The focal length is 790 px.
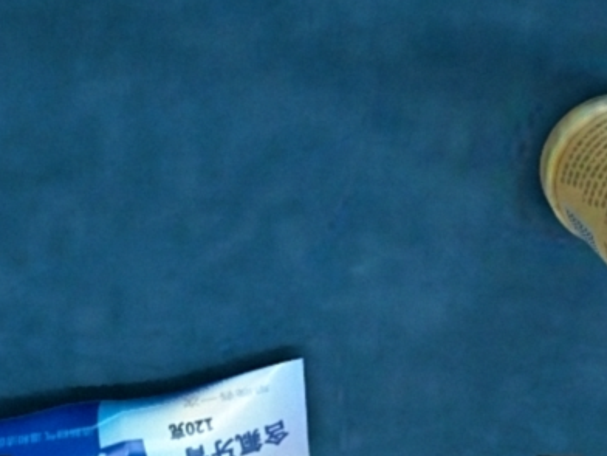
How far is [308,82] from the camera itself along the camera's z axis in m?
0.33

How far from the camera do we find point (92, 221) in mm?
346

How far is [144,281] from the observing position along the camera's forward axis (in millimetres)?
358

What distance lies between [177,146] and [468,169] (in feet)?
0.41

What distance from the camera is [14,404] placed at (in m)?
0.38

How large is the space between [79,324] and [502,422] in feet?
0.68

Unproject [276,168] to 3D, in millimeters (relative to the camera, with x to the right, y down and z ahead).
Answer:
(-12, -26, 340)

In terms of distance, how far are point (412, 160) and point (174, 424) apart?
0.16m

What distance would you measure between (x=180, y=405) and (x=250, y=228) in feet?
0.28

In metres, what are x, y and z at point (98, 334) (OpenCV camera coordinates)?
(-0.095, 0.049, 0.367)

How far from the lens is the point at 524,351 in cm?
37.8

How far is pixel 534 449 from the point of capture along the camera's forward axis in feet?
1.31

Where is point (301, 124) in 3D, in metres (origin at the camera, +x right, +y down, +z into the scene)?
(-0.001, -0.044, 0.333)

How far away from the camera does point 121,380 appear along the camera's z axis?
377 millimetres

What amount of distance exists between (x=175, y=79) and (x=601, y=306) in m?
0.22

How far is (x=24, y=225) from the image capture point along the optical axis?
0.34 m

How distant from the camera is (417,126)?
33.5cm

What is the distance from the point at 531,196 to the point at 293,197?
104 millimetres
